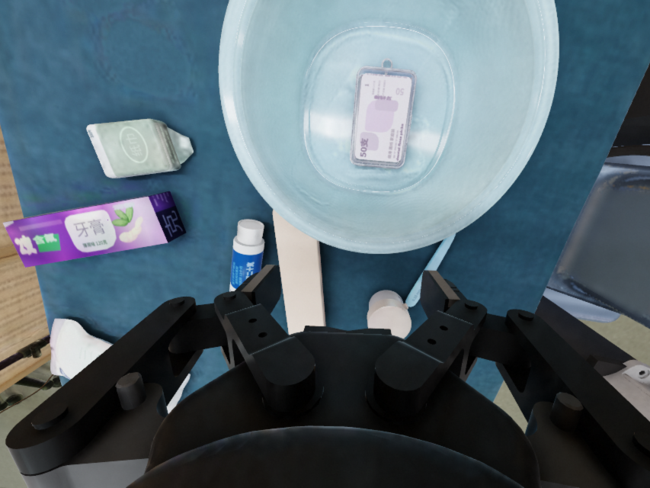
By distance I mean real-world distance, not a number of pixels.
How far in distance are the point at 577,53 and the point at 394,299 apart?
0.33 m

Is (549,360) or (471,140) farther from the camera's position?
(471,140)

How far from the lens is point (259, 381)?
62 millimetres

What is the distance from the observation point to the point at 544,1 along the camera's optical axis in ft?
0.52

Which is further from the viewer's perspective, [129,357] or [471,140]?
[471,140]

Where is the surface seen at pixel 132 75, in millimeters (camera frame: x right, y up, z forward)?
(-207, 185, 290)

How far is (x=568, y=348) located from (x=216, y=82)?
35.4 cm

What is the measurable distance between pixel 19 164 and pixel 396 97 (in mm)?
455

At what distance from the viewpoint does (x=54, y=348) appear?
407 mm

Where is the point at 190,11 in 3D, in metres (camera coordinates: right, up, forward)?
(-0.133, 0.236, 0.264)

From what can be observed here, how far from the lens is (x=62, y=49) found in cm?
29.1

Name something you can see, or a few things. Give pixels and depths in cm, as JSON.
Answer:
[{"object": "dental floss box", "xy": [391, 102], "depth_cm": 23.8}, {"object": "small pale green packet", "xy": [136, 155], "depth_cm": 29.2}, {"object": "purple toothpaste carton", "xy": [31, 234], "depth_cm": 32.2}]

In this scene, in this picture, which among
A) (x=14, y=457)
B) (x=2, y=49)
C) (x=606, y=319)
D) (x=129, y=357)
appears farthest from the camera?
(x=606, y=319)

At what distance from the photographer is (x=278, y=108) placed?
248 millimetres

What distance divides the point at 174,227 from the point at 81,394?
289mm

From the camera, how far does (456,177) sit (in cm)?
24.3

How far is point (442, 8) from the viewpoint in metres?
0.21

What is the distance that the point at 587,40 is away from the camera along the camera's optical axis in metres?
0.22
